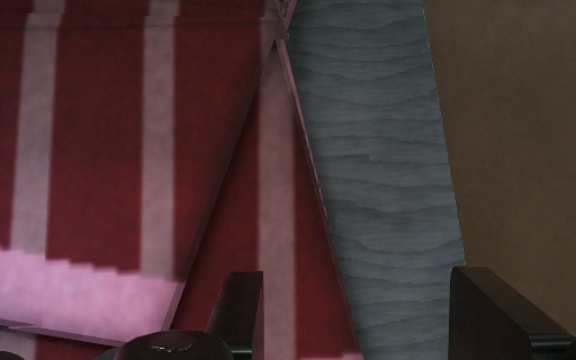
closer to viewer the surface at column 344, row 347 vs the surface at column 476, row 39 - the surface at column 344, row 347
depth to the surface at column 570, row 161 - 23.3 cm
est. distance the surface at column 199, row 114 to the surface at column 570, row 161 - 14.7 cm
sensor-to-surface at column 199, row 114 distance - 14.4 cm
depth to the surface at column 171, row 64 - 14.7 cm
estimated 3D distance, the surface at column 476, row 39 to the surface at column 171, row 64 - 13.7 cm
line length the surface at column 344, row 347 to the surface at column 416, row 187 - 4.1 cm
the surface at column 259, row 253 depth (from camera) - 14.1 cm
